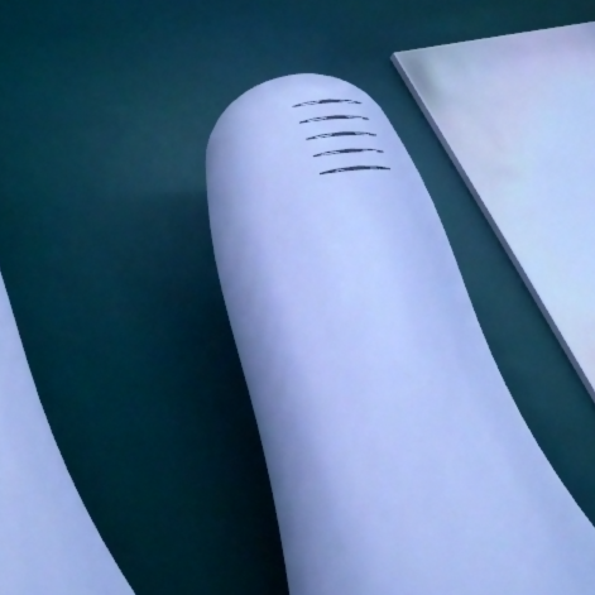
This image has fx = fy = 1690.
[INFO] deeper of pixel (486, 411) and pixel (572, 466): pixel (572, 466)
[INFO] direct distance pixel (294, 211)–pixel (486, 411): 51 millimeters
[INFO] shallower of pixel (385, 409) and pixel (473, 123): pixel (385, 409)
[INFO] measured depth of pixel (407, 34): 421 millimeters
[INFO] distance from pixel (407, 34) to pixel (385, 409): 152 millimeters
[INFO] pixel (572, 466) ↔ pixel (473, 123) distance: 92 millimeters
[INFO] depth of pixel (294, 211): 312 millimeters
